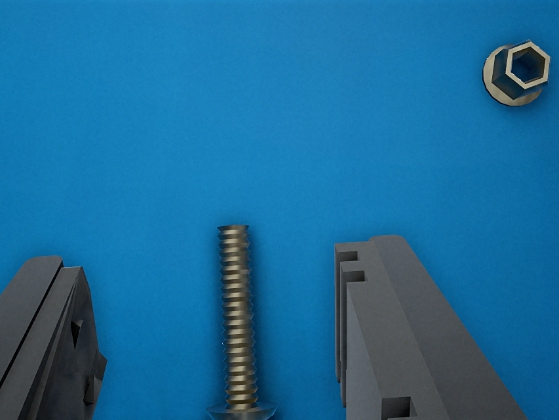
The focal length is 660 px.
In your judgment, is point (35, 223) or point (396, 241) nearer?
point (396, 241)

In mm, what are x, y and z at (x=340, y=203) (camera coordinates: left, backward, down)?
(-9, -101, -1)

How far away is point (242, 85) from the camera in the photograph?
0.10 meters

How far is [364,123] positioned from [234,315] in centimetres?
3.5

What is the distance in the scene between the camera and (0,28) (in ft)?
0.33

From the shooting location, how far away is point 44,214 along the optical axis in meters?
0.10

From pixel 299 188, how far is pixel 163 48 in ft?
0.10

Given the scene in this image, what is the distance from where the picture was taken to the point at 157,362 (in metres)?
0.10

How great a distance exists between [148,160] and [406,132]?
0.130ft

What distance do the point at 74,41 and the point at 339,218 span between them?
0.05 meters

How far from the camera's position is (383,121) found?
10.2 cm

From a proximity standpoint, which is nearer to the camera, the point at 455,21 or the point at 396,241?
the point at 396,241

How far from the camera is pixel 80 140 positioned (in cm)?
10.0

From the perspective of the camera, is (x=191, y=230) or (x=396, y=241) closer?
(x=396, y=241)

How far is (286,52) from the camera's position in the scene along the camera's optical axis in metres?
0.10

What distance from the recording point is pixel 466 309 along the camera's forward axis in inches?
3.96

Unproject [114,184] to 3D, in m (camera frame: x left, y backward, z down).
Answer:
(0.025, -0.100, -0.004)
